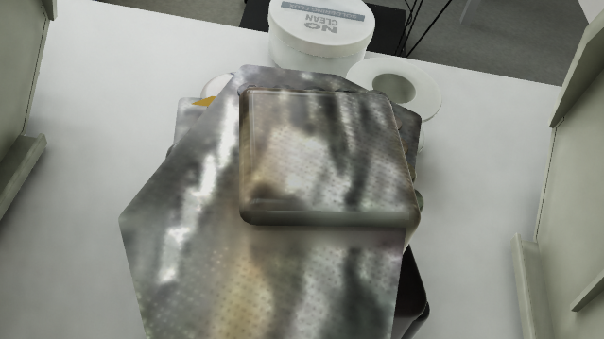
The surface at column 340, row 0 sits 32.3cm from the camera.
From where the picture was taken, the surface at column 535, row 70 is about 209.4cm away.
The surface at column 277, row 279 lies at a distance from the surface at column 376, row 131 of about 6.0cm.
